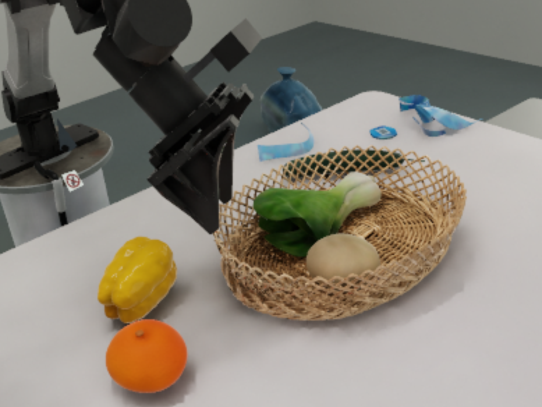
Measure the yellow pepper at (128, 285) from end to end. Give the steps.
Real size ~ 9.5 cm
Edge pixels: (104, 310), (168, 246)
Size in the image = sqrt((168 - 104)**2 + (310 - 246)**2) = 91 px
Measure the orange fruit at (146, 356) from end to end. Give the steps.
Real size ~ 7.0 cm
Edge pixels: (119, 384), (174, 329)
Size in the image = sqrt((174 - 119)**2 + (384 - 329)**2) = 78 px
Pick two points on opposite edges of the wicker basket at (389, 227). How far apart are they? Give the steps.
Real size ~ 30.1 cm
Edge pixels: (224, 275), (463, 183)
Size in the image = sqrt((463 - 224)**2 + (275 - 183)**2) = 256 px
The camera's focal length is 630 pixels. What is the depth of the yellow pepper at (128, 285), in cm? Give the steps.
Distance = focal length * real size / size in the image = 630 * 9.5 / 91 = 65.8 cm
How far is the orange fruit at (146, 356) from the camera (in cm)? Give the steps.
Distance = focal length * real size / size in the image = 630 * 7.0 / 78 = 56.5 cm
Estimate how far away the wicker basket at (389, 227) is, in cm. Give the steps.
Distance = focal length * real size / size in the image = 630 * 30.1 / 256 = 74.1 cm
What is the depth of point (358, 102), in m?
1.115
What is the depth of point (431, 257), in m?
0.659
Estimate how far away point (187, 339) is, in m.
0.642
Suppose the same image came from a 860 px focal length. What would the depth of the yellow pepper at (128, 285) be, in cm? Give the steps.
Distance = focal length * real size / size in the image = 860 * 9.5 / 91 = 89.8 cm
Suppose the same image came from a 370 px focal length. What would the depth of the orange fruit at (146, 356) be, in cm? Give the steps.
Distance = focal length * real size / size in the image = 370 * 7.0 / 78 = 33.2 cm
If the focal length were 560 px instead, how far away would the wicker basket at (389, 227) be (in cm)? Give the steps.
Distance = focal length * real size / size in the image = 560 * 30.1 / 256 = 65.8 cm
